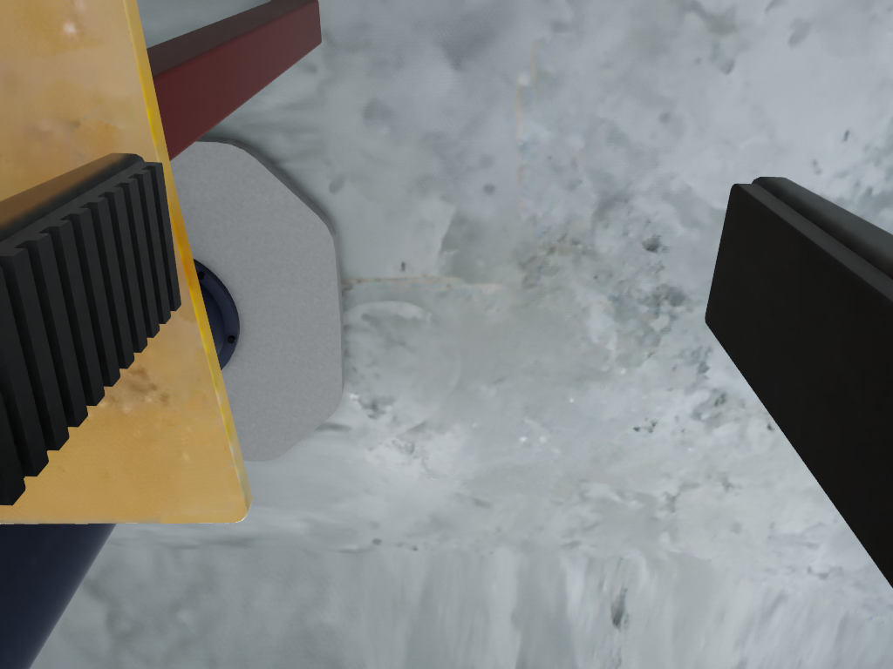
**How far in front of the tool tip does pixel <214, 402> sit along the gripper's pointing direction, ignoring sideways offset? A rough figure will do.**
8 cm

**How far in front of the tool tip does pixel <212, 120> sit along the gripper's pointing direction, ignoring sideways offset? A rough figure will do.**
41 cm

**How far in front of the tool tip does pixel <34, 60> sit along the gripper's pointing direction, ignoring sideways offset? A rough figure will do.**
7 cm

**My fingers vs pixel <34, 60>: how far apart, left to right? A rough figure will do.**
10 cm to the left

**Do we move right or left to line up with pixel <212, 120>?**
Left

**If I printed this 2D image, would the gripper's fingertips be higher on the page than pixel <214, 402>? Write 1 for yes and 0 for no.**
1

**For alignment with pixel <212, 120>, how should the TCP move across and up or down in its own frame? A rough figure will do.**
17 cm to the left, then 6 cm down

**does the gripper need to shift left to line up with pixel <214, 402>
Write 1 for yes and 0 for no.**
1

